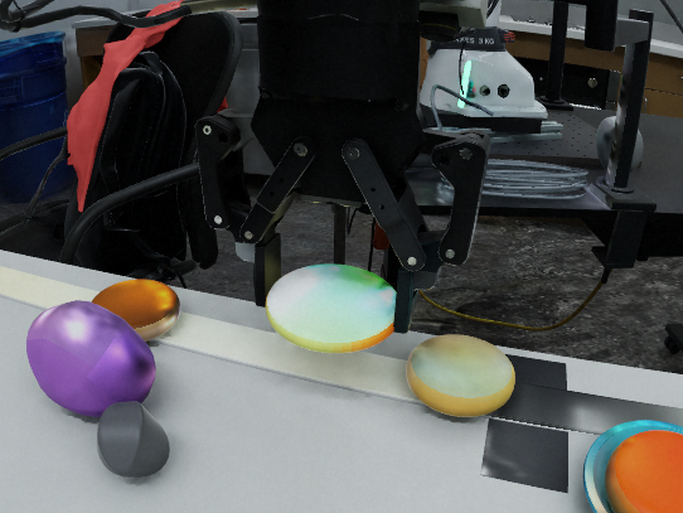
Input: Where along the depth axis is the purple toy at (86, 380), counting from the camera?
[a] 16.1 cm
[b] 41.8 cm
[c] 25.9 cm
[d] 67.3 cm
Output: [c] 25.9 cm
Input: Does the black backpack at (150, 106) appear deeper in the image than the iridescent white disc at (344, 323)?
[a] Yes
[b] No
Output: [a] Yes
Input: What's the depth of point (148, 168) in this frame?
[a] 73.1 cm
[b] 103.1 cm
Output: [b] 103.1 cm
Input: Find out if point (48, 253) is farther than 170 cm from the camera
[a] No
[b] Yes
Output: [a] No
Input: the depth at point (432, 20)?
[a] 28.1 cm
[b] 13.1 cm
Output: [a] 28.1 cm
Input: Range to point (354, 450)?
[a] 161.8 cm
[b] 49.8 cm
[c] 89.8 cm
[d] 27.6 cm
Output: [d] 27.6 cm
Input: Is distance camera to point (164, 73) smaller than 300 cm?
[a] Yes
[b] No
Output: [a] Yes
Input: What's the distance from my viewpoint to point (512, 82)?
[a] 9.1 cm
[b] 85.4 cm
[c] 19.1 cm
[d] 40.4 cm
Output: [b] 85.4 cm
